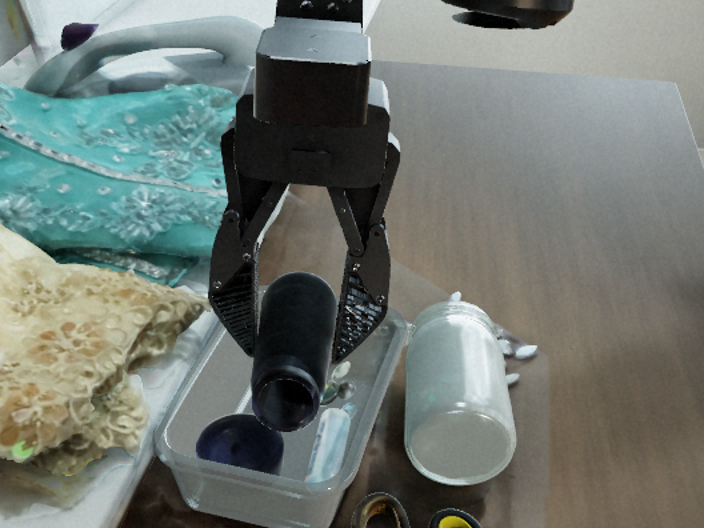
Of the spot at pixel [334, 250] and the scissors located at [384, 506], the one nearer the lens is the scissors located at [384, 506].
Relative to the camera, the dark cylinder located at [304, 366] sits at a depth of 518 mm.
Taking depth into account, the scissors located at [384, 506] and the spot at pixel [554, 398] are 160 mm apart.
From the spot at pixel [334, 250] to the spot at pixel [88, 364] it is 312 mm.
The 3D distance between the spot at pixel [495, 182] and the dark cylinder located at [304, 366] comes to 436 mm.
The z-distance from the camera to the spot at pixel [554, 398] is 658 mm.
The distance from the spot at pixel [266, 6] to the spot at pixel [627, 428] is 731 mm.
